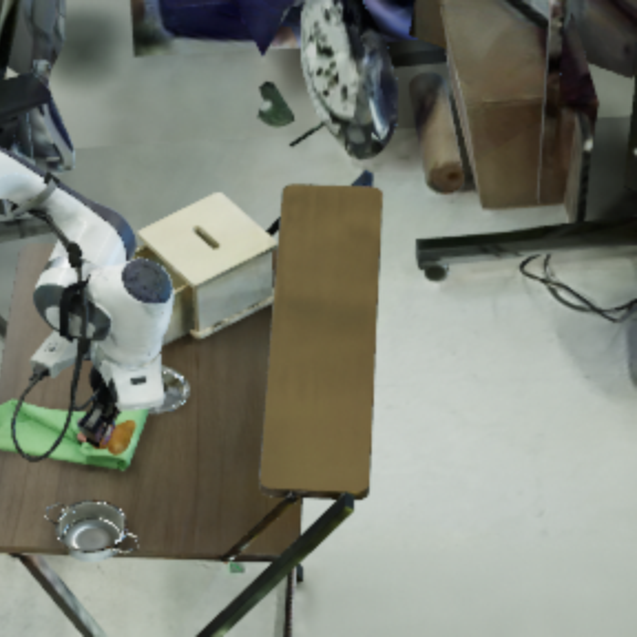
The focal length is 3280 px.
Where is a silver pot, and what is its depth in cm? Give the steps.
Position in the image: (96, 518)
Edge pixels: (57, 537), (127, 524)
Size in the image = √((127 - 57)² + (537 - 524)²) = 71 px
True size ≈ 9.8 cm
Depth = focal length · true size / size in the image = 3280 · 9.8 / 71 = 452.7 cm
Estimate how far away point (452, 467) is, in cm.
557.0
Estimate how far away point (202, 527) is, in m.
4.507
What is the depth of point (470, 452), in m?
5.596
